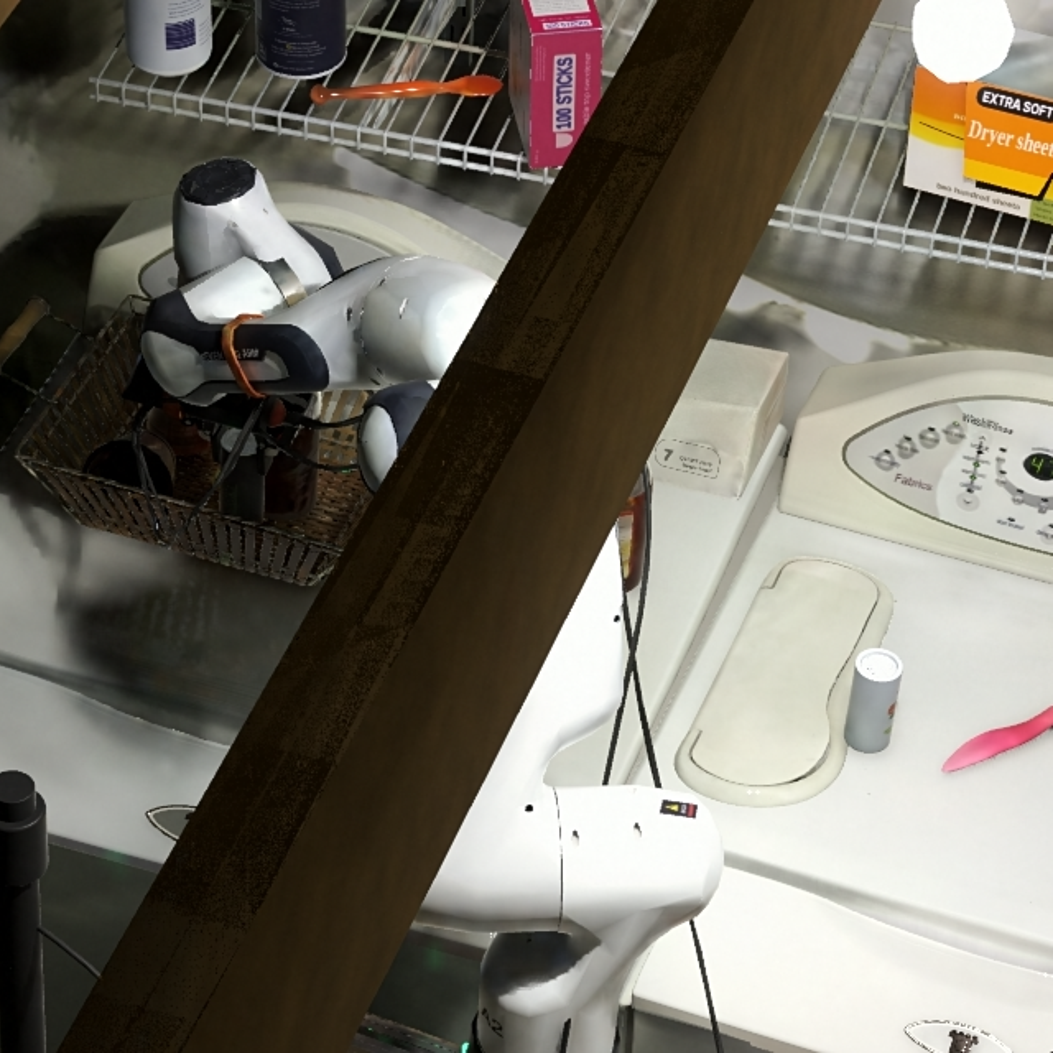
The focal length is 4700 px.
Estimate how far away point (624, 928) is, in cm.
356.1
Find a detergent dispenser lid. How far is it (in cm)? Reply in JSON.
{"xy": [788, 629], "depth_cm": 418.6}
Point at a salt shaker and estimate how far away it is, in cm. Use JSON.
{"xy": [866, 705], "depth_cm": 404.5}
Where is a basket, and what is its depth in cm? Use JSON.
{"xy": [32, 315], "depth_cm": 434.7}
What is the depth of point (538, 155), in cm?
420.4
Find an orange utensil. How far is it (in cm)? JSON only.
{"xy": [412, 91], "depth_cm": 428.8}
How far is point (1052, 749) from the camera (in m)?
4.086
